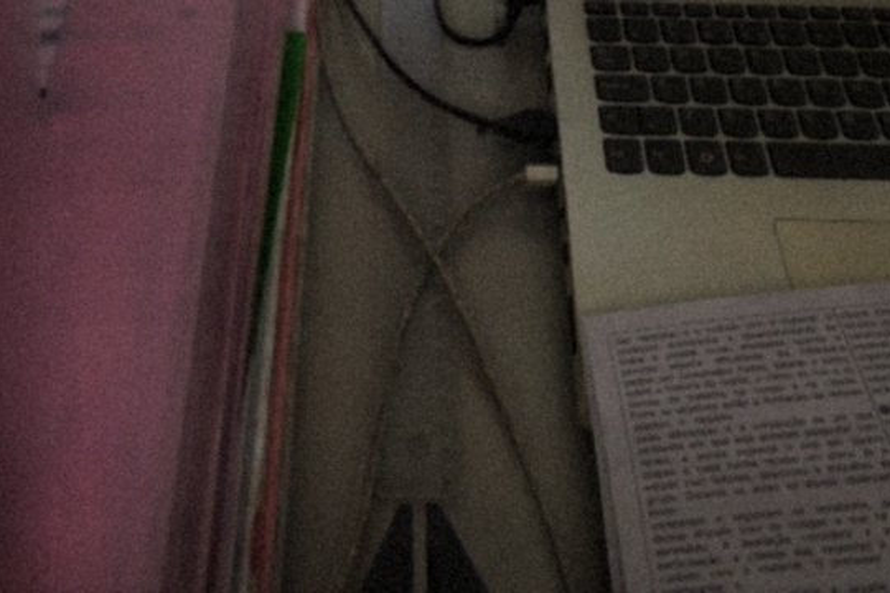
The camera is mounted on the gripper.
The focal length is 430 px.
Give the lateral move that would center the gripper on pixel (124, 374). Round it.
Left by 8 centimeters.

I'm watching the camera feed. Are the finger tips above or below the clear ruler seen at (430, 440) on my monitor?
The finger tips appear below the clear ruler seen at (430, 440) in the photo.

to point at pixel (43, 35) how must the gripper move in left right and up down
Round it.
Left by 14 centimeters, up by 12 centimeters.

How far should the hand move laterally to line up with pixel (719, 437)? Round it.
Right by 11 centimeters.

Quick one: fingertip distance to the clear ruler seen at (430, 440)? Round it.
7 centimeters.

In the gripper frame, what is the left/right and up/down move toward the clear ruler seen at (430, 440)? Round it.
Right by 1 centimeter, down by 3 centimeters.

